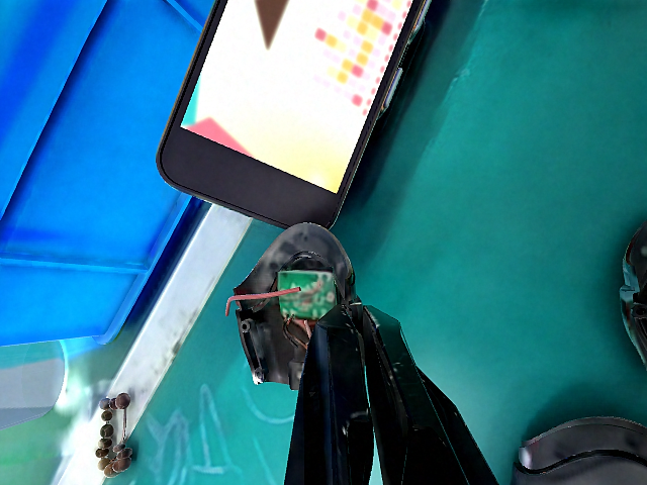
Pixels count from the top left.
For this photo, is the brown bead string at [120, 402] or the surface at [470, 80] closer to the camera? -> the surface at [470, 80]
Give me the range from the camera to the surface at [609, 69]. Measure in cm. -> 12.8 centimetres
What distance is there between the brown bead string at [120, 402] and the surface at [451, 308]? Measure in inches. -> 8.6 inches
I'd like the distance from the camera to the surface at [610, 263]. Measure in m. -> 0.118 metres
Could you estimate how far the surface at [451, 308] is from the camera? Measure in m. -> 0.139 metres
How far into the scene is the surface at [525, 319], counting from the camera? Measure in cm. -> 12.7 centimetres
